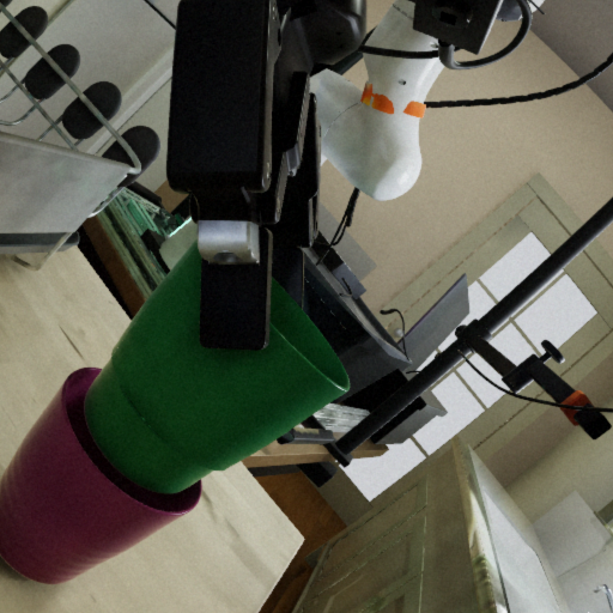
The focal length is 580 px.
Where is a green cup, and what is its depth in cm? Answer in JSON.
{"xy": [198, 395], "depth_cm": 18.9}
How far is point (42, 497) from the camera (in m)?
0.204
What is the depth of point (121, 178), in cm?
38.4
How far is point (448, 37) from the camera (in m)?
0.258
